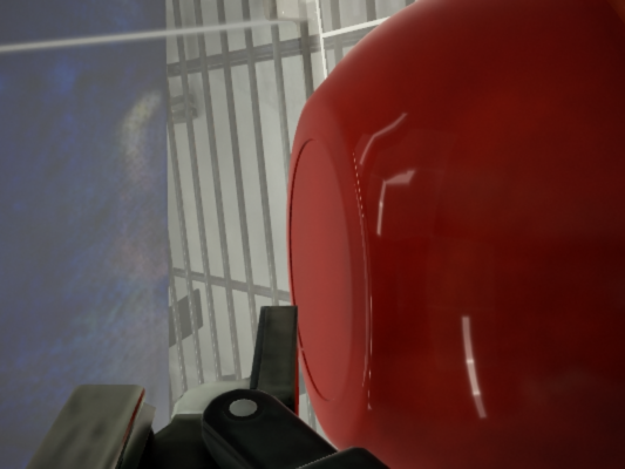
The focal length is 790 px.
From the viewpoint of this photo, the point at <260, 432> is eleven centimetres away.
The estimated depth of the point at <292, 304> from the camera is twenty-three centimetres.
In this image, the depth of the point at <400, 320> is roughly sixteen centimetres.
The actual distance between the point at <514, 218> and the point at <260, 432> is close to six centimetres.
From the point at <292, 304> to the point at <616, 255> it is eleven centimetres.
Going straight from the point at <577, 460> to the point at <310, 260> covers nine centimetres.
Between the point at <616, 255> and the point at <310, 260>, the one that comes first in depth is the point at <616, 255>.
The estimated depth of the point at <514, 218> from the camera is fourteen centimetres.
